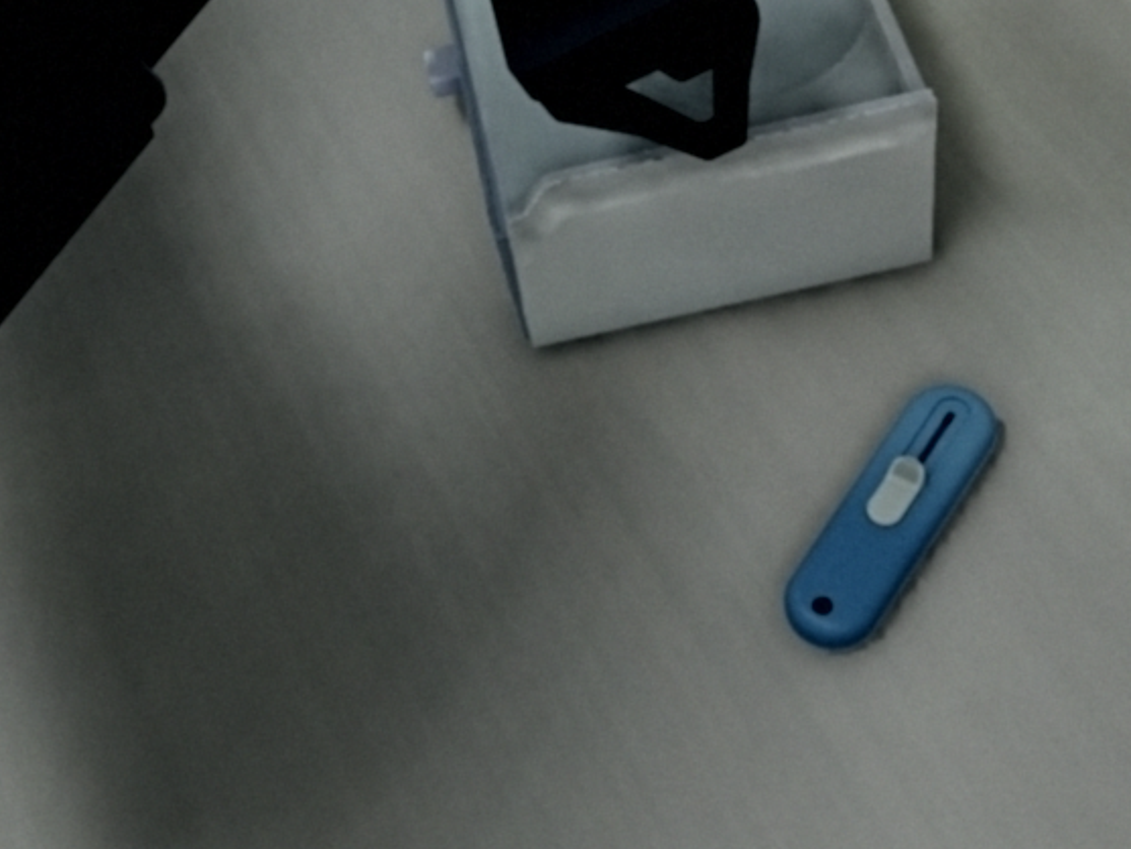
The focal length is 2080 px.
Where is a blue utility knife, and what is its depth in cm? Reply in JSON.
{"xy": [878, 510], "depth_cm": 65.7}
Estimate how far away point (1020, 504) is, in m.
0.667
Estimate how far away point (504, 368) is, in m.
0.737
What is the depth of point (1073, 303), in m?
0.714
